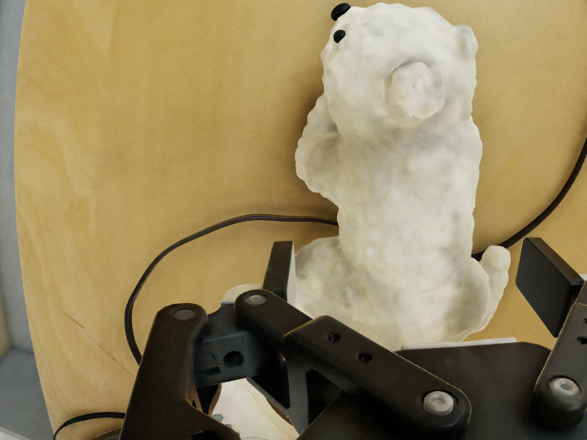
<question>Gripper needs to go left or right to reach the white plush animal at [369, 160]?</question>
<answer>left</answer>
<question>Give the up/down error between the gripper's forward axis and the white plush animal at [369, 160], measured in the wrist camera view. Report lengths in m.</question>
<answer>0.033m up</answer>
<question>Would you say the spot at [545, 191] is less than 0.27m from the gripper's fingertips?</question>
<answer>yep</answer>
